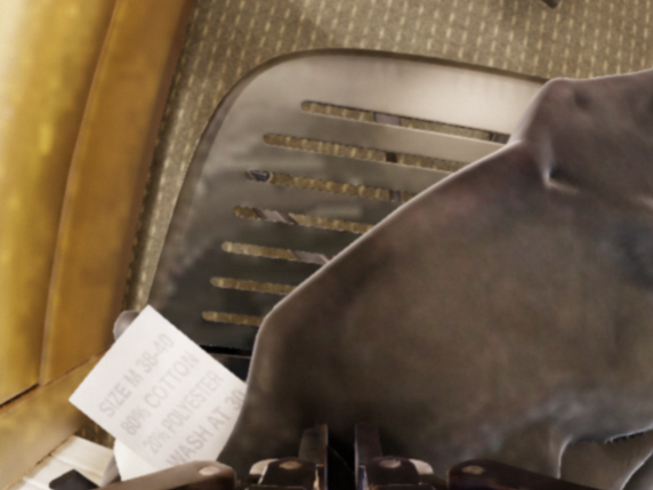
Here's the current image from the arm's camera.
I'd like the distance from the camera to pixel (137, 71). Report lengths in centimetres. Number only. 63.4
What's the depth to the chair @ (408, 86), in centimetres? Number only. 36.9
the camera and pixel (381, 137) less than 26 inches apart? yes
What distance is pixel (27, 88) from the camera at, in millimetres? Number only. 439
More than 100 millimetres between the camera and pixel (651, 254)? yes
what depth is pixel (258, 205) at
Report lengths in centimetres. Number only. 37.3
